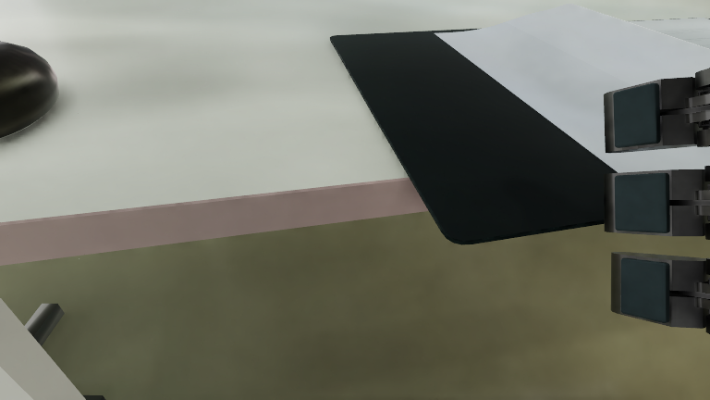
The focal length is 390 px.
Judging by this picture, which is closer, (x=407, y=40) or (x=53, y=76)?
(x=53, y=76)

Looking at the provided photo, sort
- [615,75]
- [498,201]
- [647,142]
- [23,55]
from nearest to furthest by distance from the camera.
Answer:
[647,142] → [498,201] → [23,55] → [615,75]

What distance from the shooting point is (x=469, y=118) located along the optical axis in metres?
0.263

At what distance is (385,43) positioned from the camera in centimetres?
39.8

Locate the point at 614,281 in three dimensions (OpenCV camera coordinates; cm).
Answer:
(10.7, 3.4, 16.2)

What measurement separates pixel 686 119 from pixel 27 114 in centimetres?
33.8

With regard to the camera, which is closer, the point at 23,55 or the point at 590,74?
the point at 23,55

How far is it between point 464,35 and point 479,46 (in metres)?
0.040

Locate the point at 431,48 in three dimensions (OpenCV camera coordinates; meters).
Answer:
(0.075, -0.149, 0.385)

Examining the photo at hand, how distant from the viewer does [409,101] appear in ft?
0.932

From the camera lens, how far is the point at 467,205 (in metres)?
0.189

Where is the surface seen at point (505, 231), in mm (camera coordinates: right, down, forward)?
(67, 14, 174)

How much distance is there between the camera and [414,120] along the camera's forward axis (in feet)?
0.851

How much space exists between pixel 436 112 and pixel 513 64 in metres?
0.130

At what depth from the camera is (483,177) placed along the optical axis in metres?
0.208

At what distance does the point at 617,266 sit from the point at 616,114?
6.1cm

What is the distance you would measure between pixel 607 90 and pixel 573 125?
6.9 cm

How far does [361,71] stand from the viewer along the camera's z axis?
331mm

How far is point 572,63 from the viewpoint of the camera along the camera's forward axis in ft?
1.100

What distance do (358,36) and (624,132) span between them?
31.8 cm

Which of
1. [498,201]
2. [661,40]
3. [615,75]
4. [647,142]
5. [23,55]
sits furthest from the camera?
[661,40]

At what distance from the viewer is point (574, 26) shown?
1.281 ft

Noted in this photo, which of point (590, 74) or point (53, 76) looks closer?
point (53, 76)
